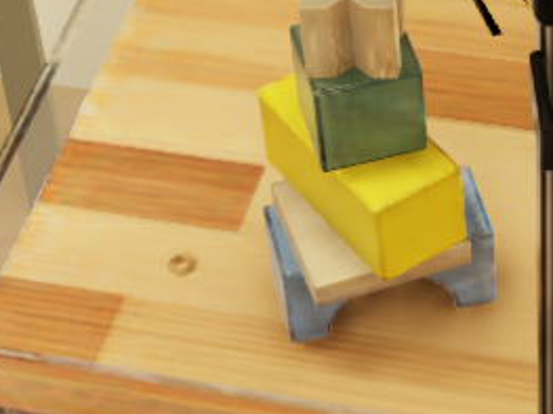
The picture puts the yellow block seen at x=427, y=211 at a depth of 71.6 centimeters.
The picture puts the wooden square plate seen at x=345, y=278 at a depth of 72.9 centimeters.
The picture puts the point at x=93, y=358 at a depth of 76.8 centimeters.
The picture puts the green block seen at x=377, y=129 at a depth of 70.8 centimeters.
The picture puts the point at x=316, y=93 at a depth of 69.5 centimeters.
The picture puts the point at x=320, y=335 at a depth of 76.3 centimeters.
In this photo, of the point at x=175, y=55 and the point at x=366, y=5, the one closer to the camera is the point at x=366, y=5.
